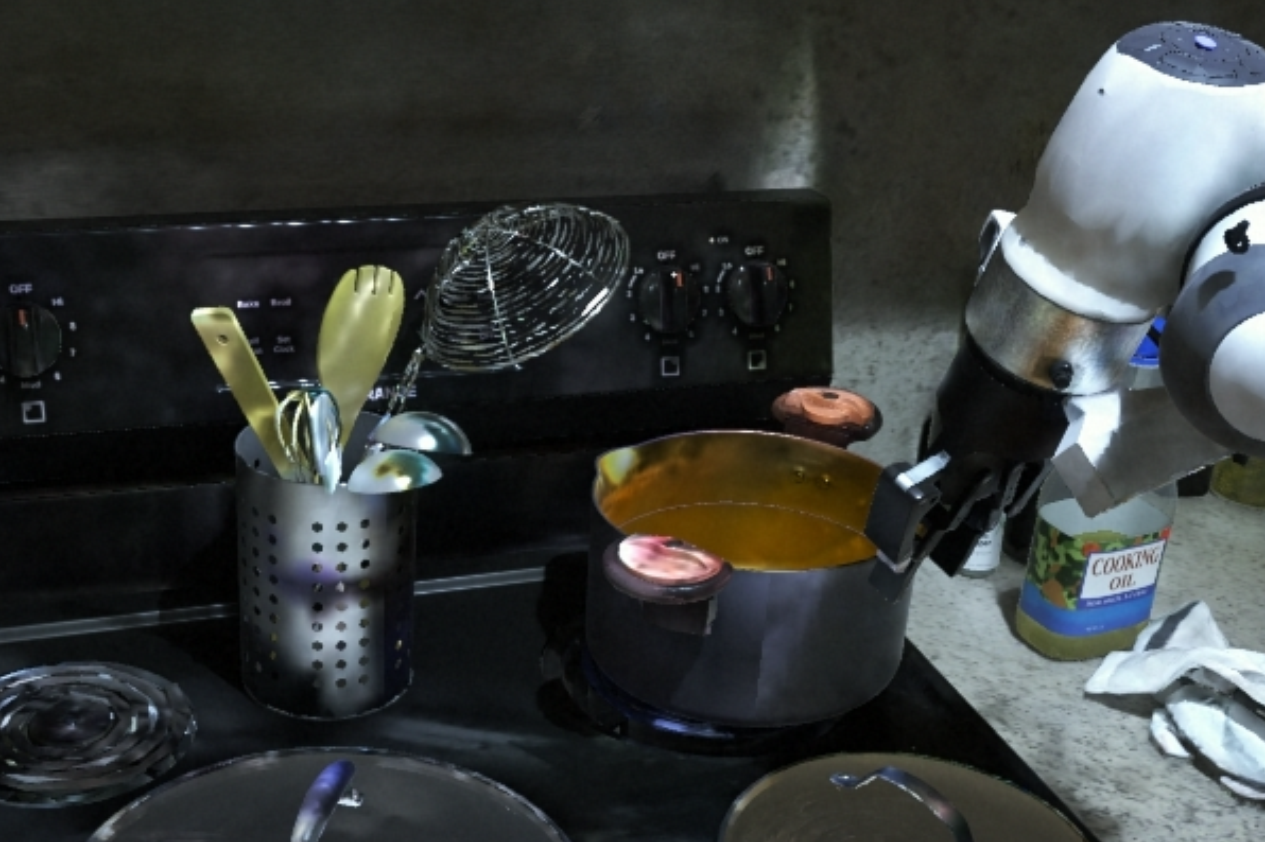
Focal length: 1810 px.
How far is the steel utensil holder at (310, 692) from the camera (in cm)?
121.7
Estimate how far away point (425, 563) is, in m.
1.422
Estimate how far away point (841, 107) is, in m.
1.498
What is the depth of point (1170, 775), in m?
1.314
